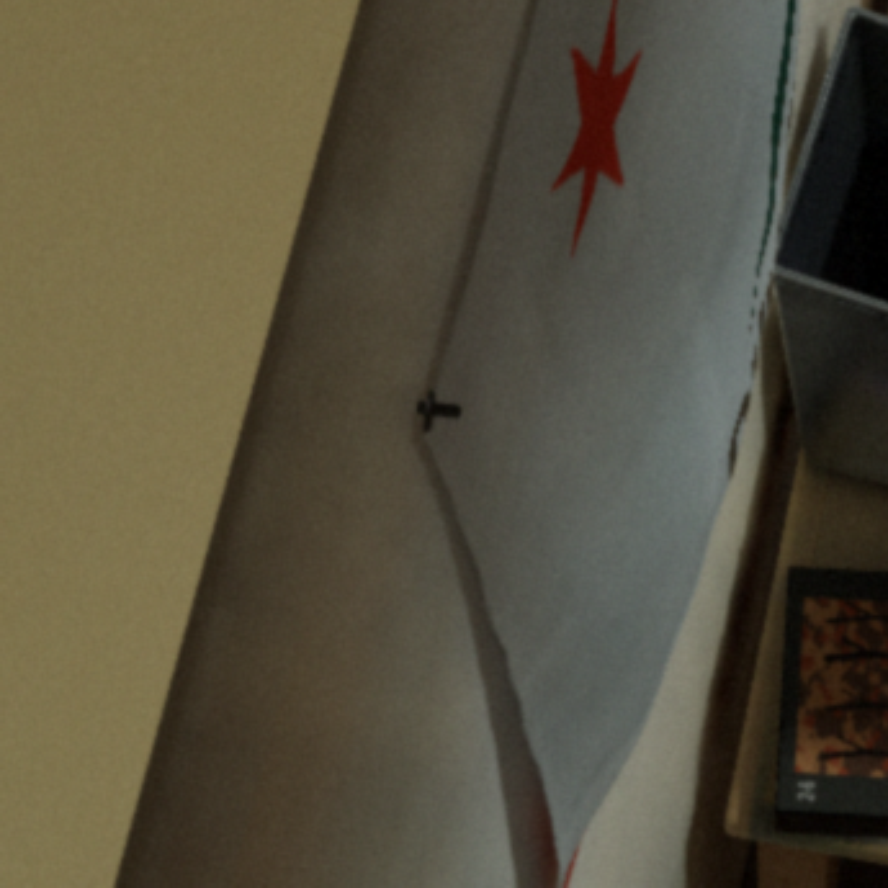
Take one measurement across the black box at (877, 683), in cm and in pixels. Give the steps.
Physical size ≈ 20.1 cm
Endpoints: (869, 836), (884, 572)
Size in the image = √((884 - 869)² + (836 - 572)²) = 264 px
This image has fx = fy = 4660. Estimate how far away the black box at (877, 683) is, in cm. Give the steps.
Distance = focal length · physical size / size in the image = 4660 · 20.1 / 264 = 354.8 cm
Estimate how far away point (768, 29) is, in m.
2.555
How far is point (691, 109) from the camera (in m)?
2.381
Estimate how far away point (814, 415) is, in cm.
352.0
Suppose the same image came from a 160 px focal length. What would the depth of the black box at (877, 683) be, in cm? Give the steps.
Distance = focal length · physical size / size in the image = 160 · 20.1 / 264 = 12.2 cm
